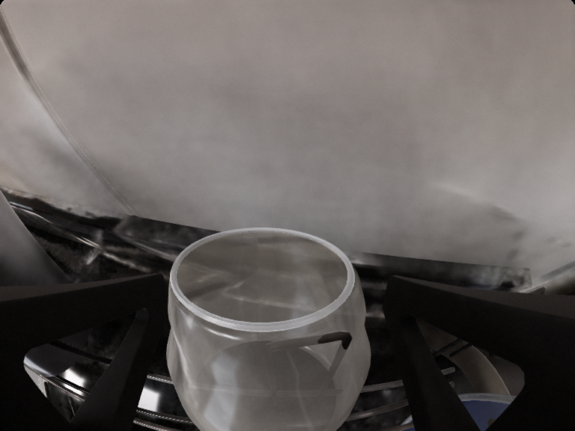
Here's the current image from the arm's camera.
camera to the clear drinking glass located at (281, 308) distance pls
5.6 cm
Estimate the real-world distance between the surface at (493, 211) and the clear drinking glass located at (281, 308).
10.2 cm
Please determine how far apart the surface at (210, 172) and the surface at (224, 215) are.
3.7 cm
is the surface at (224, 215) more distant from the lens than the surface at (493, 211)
Yes
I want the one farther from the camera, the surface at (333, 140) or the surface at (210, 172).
The surface at (210, 172)
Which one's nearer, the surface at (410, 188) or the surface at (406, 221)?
The surface at (410, 188)
